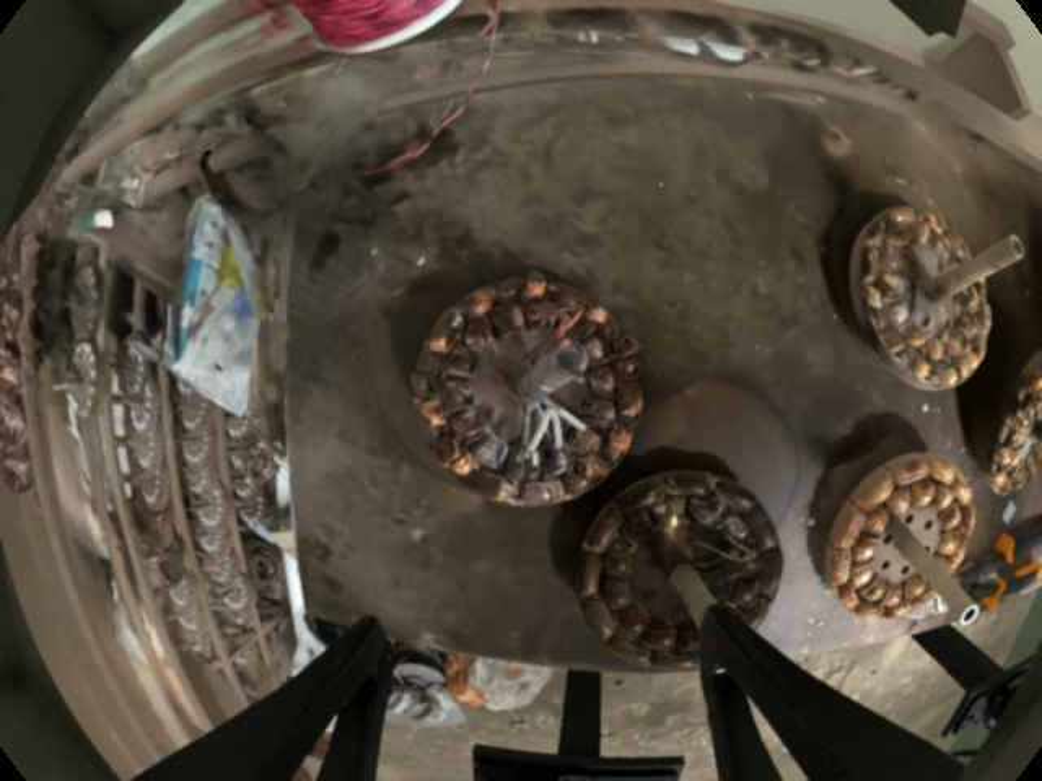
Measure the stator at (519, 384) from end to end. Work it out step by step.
Real size ≈ 13.8 cm
Opposite edges: (446, 311), (608, 473)
Apparent size = √((608 − 446)² + (473 − 311)²) = 229 px
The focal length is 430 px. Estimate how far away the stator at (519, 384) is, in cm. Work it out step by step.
Distance = focal length × real size / apparent size = 430 × 13.8 / 229 = 25.9 cm
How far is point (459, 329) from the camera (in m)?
0.260
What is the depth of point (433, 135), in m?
0.293
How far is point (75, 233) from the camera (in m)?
0.432
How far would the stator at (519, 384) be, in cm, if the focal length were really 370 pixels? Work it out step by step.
Distance = focal length × real size / apparent size = 370 × 13.8 / 229 = 22.3 cm
